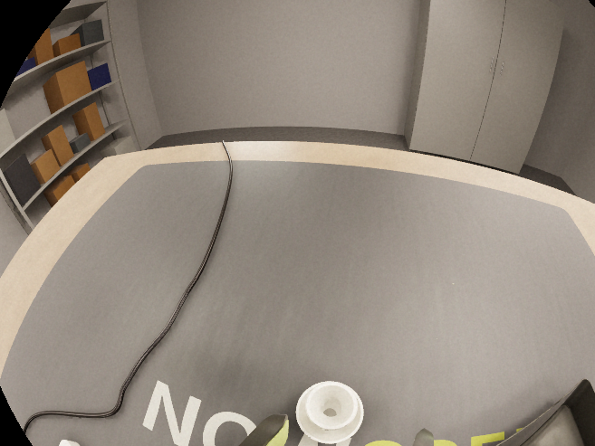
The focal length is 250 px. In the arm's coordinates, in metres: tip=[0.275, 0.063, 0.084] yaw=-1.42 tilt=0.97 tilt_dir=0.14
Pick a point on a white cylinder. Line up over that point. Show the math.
White cylinder: at (329, 412)
Where the gripper would land: (324, 419)
Gap right in the image ≈ 0.002 m
Gap up in the image ≈ 0.007 m
Image right, in the arm's axes = (cos(yaw), sin(yaw)) = (cos(-1.42), sin(-1.42)) = (0.150, -0.989)
Image up, in the arm's axes = (-sin(yaw), cos(yaw)) = (0.989, 0.150)
Move = gap right × image right + gap up × image up = 0.002 × (0.150, -0.989) + 0.007 × (0.989, 0.150) = (0.007, -0.001) m
Target = tip + move = (0.275, 0.063) + (0.007, -0.001) = (0.282, 0.062) m
Length of the move = √(0.007² + (-0.001)²) = 0.007 m
Lined up before moving (within 0.02 m)? 0.007 < 0.02, so yes
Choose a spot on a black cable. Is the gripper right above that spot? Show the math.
Black cable: at (186, 293)
Where the gripper would land: (324, 419)
Gap right in the image ≈ -0.119 m
Gap up in the image ≈ 0.091 m
Image right, in the arm's axes = (cos(yaw), sin(yaw)) = (cos(-1.42), sin(-1.42)) = (0.150, -0.989)
Image up, in the arm's axes = (-sin(yaw), cos(yaw)) = (0.989, 0.150)
Move = gap right × image right + gap up × image up = -0.119 × (0.150, -0.989) + 0.091 × (0.989, 0.150) = (0.072, 0.131) m
Target = tip + move = (0.275, 0.063) + (0.072, 0.131) = (0.347, 0.194) m
Length of the move = √(0.072² + 0.131²) = 0.149 m
Lined up (within 0.02 m)? 0.149 ≥ 0.02, so no
